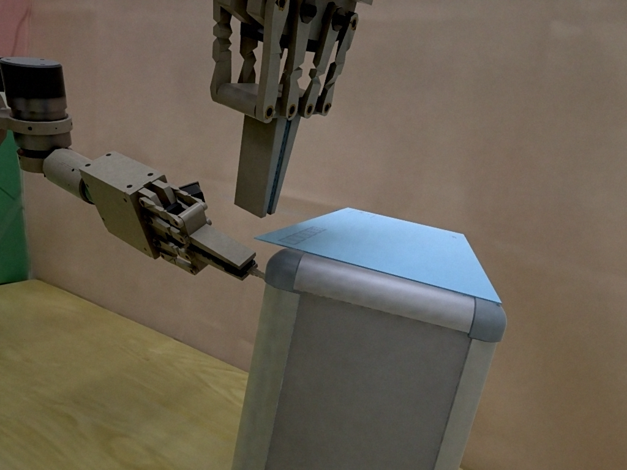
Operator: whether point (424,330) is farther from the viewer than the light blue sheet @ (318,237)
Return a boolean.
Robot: false
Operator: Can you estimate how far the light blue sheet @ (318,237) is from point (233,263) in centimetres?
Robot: ~14.5 cm
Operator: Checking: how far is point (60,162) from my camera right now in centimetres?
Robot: ~44.7 cm
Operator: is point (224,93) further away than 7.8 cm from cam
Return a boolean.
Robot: true
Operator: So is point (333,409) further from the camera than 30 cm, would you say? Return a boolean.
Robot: false
